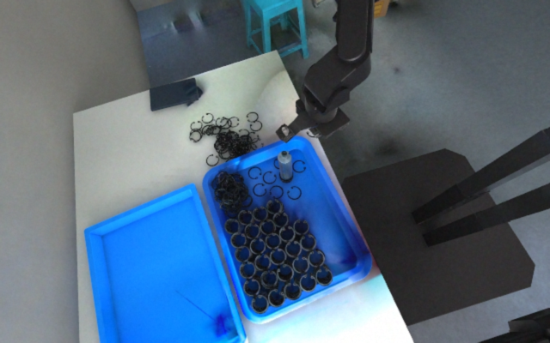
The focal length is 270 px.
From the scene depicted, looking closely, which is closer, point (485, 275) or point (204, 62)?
point (485, 275)

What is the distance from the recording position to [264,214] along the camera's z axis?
68.3 cm

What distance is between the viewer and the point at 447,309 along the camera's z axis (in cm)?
98.4

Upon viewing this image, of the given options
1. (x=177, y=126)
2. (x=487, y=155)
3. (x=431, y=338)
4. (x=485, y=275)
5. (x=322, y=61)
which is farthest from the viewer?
(x=487, y=155)

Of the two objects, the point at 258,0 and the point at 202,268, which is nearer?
the point at 202,268

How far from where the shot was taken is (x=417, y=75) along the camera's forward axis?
5.622 ft

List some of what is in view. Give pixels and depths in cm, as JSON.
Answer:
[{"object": "upright cylinder", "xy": [286, 163], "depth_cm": 60.5}, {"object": "dark grey block", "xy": [164, 99], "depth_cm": 84.6}, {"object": "turquoise stool", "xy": [276, 6], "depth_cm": 145.9}]

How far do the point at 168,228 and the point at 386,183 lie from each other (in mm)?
913

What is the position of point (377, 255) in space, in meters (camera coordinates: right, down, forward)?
(0.408, 0.336, 1.074)

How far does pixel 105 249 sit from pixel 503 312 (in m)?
1.566

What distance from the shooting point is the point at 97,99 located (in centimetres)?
107.0

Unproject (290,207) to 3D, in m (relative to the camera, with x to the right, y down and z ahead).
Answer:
(0.038, 0.090, 0.685)

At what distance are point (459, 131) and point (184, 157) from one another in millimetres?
1526

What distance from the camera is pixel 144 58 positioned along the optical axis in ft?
6.385

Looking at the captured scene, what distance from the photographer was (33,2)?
2.874 ft

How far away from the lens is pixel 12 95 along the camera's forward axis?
0.663 m

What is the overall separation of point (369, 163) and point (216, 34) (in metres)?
1.443

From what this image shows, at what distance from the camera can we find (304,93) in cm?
50.6
